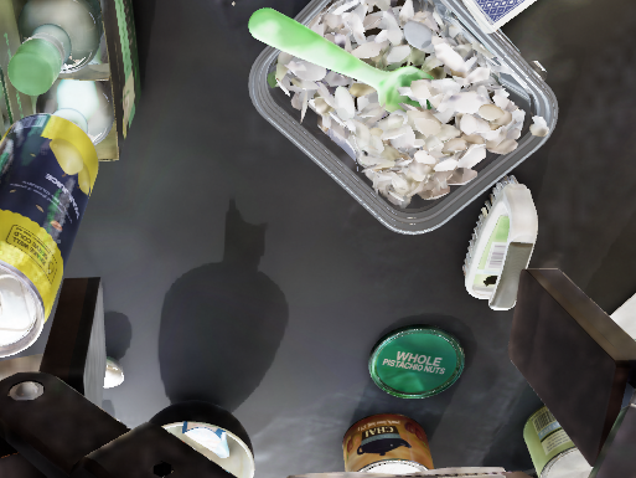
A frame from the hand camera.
Operator: Can you tell me whether the point at (160, 142) or the point at (11, 200) is closer to the camera?
Robot: point at (11, 200)
Operator: Can you tell me whether the point at (275, 142) or the point at (326, 328) is closer to the camera?
Robot: point at (275, 142)
Operator: Can you tell me whether the point at (200, 353) or the point at (543, 325) is closer to the camera?
Robot: point at (543, 325)
Operator: Let me know the depth of the point at (4, 68). Measure in cm. Digits only.
Robot: 42.5
Operator: Checking: how far is the point at (11, 200) from the point at (160, 142) in cm? Digits only.
Robot: 27.9
